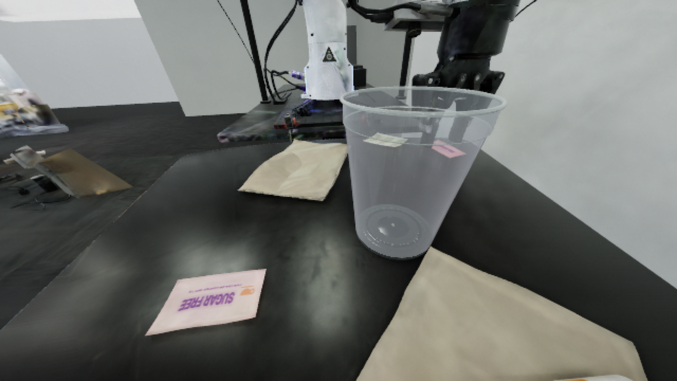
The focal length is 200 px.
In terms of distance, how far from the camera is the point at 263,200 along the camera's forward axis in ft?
0.75

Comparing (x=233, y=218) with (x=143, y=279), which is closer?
(x=143, y=279)

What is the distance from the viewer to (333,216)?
20.2cm

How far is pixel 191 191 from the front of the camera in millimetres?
249

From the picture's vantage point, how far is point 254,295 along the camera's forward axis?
0.437ft

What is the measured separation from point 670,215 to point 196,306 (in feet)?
3.45

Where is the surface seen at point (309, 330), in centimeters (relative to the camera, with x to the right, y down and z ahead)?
(-1.7, 8.2, 11.8)

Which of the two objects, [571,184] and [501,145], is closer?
[571,184]

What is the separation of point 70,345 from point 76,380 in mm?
25

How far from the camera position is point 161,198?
23.7cm

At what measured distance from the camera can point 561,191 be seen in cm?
77.7

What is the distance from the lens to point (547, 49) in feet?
2.57

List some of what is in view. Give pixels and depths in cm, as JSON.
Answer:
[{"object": "clear cup", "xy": [401, 179], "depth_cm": 11.0}, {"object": "pink packet", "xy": [242, 301], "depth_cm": 13.0}, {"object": "tan paper", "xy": [270, 179], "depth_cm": 25.6}]

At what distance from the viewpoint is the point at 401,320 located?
0.12m

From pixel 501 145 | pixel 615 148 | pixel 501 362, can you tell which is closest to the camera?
pixel 501 362

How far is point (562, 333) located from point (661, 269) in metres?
0.90

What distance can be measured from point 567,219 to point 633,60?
835mm

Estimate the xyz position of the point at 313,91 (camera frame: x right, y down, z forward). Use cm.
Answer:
(-7.6, -30.1, 60.9)
